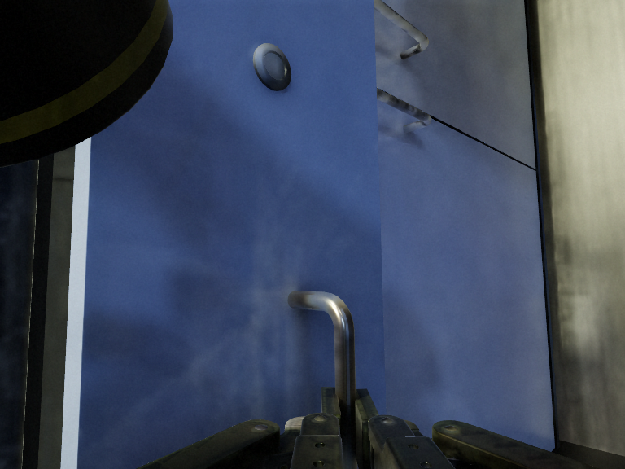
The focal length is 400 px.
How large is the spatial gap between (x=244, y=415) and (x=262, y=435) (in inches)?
1.90

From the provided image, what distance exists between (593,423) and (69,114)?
2.849 feet

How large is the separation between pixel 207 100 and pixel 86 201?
0.061m

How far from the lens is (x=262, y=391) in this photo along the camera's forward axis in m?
0.164

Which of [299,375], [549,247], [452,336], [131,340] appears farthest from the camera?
[549,247]

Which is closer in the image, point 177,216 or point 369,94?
point 177,216

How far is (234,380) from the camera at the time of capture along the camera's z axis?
0.510 feet

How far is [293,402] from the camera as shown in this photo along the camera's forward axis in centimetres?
17.5

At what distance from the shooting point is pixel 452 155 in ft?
1.544

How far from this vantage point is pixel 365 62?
233mm

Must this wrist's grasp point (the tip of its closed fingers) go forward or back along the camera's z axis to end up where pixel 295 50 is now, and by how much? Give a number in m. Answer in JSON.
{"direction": "forward", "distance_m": 0.026}

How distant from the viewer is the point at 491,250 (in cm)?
52.6

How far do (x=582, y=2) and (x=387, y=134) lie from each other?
62.0cm

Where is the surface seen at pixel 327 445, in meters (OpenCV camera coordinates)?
(0.004, 0.051, 0.095)

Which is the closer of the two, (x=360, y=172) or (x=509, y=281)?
(x=360, y=172)

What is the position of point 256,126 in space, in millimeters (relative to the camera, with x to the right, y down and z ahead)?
(-24, -47, 173)

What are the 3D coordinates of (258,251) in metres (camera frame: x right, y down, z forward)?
(-0.023, 0.007, 0.168)

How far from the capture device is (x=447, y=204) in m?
0.451

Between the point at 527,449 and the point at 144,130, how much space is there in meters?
0.152

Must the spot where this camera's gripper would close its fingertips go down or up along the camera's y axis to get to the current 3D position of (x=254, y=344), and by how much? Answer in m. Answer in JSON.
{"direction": "up", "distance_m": 0.031}

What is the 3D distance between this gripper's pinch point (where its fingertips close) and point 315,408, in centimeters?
2.1

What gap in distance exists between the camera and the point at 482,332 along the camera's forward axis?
1.605ft

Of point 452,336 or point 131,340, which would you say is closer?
point 131,340

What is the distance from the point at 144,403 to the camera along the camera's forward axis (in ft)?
0.431

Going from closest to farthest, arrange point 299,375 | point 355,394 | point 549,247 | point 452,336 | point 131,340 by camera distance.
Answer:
1. point 131,340
2. point 355,394
3. point 299,375
4. point 452,336
5. point 549,247

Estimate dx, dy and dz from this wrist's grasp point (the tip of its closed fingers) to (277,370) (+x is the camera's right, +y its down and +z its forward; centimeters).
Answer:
(-2.8, -1.8, 0.3)

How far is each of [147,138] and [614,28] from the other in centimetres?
84.7
